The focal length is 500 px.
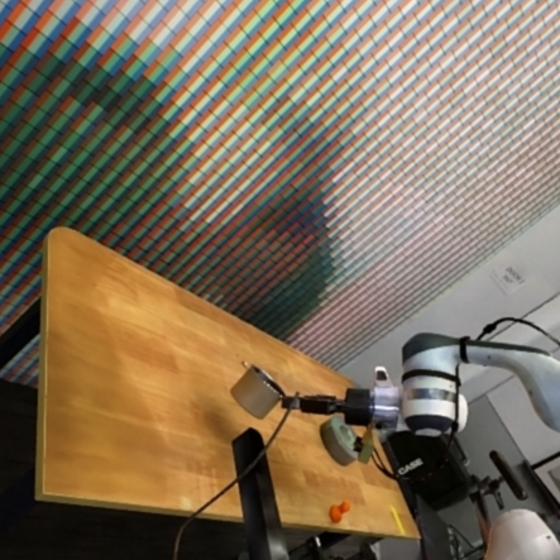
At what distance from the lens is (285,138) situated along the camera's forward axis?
137.4 cm

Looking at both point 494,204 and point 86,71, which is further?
point 494,204

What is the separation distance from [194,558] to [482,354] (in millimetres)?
1382

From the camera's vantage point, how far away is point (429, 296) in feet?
6.711

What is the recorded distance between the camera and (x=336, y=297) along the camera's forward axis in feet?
6.157

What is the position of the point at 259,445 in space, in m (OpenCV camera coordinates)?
(-0.020, 0.171, 0.510)

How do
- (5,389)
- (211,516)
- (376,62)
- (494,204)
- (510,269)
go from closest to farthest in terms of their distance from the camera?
(211,516), (376,62), (5,389), (494,204), (510,269)

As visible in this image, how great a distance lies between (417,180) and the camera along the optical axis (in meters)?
1.608

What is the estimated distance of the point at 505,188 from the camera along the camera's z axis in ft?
5.739

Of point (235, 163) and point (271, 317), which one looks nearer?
point (235, 163)

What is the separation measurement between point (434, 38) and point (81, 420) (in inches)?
47.48

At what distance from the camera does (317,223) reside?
160.4 cm

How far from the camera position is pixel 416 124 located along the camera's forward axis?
4.814 ft

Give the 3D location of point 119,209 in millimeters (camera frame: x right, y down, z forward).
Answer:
(-413, -180, 1367)

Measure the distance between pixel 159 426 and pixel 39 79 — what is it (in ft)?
2.469

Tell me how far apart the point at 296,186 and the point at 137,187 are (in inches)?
17.23

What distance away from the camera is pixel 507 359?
2.679 ft
